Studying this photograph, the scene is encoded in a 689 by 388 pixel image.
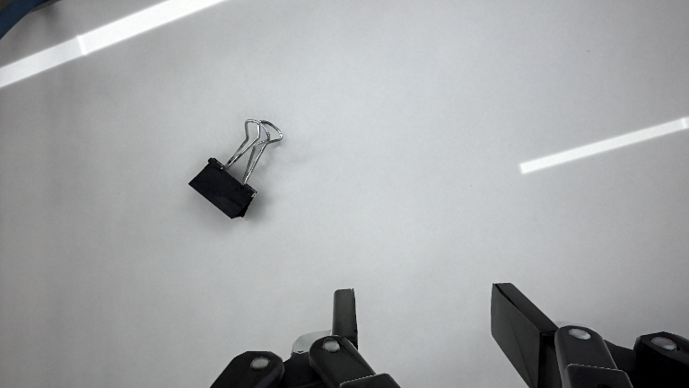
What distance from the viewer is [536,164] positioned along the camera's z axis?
0.226 meters

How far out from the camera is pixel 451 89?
231 millimetres

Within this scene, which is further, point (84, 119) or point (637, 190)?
point (84, 119)

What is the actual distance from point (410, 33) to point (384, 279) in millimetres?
135

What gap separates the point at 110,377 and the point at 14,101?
0.597 feet

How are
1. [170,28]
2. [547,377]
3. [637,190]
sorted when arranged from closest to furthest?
[547,377], [637,190], [170,28]

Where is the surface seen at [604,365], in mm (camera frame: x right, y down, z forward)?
(60, 40, 101)

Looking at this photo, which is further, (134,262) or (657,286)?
(134,262)

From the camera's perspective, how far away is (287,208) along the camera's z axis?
0.247m

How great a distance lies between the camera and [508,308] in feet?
0.470

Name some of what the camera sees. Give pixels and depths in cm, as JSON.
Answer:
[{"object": "black binder clip", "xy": [212, 180], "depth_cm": 24.1}]

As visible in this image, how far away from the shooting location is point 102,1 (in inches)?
10.16

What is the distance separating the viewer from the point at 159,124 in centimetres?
25.7

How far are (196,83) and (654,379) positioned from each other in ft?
0.801

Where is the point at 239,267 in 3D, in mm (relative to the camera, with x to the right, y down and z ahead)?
(-61, 43, 253)

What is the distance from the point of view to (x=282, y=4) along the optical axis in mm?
242

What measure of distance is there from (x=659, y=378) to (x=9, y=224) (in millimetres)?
337

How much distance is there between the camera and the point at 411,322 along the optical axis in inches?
9.45
